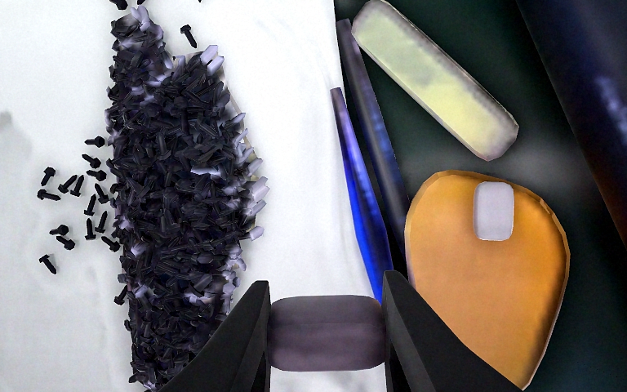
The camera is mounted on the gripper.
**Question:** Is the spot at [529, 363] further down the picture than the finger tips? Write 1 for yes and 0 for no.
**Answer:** 1.

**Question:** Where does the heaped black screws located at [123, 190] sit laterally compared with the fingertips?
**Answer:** Approximately 0.078 metres to the left.

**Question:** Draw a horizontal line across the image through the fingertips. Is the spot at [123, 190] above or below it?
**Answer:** In the image, the spot at [123, 190] is above the fingertips.

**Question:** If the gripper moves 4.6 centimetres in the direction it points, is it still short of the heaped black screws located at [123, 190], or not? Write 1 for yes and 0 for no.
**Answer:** 1

